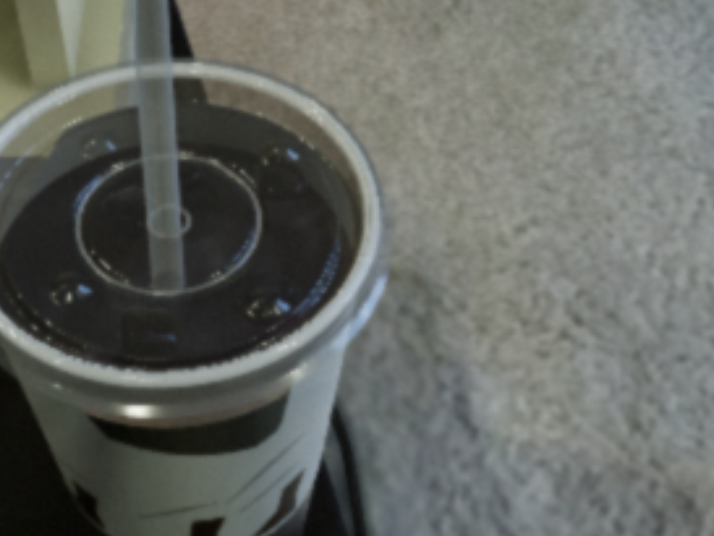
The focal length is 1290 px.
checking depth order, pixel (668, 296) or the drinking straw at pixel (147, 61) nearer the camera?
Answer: The drinking straw at pixel (147, 61) is in front.
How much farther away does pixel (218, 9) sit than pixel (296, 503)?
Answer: Around 803 millimeters deeper.
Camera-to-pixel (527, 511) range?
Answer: I'd say 842 millimeters.
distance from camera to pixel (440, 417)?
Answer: Approximately 883 millimeters.
